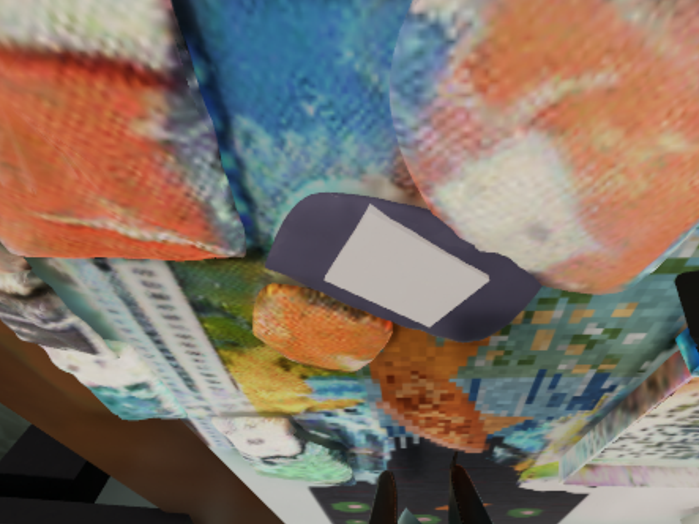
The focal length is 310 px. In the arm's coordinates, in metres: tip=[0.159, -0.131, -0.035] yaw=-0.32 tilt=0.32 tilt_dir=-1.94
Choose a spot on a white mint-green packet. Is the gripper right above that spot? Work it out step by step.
White mint-green packet: pixel (272, 460)
Spot straight below the gripper: (418, 411)
Gap right in the picture: about -0.057 m
Gap up in the picture: about -0.028 m
Picture right, in the arm's axes = (cos(yaw), sin(yaw)) = (cos(-0.32), sin(-0.32)) = (0.949, -0.315)
Picture up, in the arm's axes = (-sin(yaw), cos(yaw)) = (0.315, 0.949)
Move = gap right * picture right + gap up * picture up = -0.057 * (0.949, -0.315) + (-0.028) * (0.315, 0.949) = (-0.063, -0.009) m
Goal = tip + move = (0.159, -0.131) + (-0.063, -0.009) = (0.096, -0.140) m
Distance to move = sqrt((-0.063)^2 + (-0.009)^2) = 0.064 m
Lined up (within 0.02 m)? 0.064 >= 0.02, so no
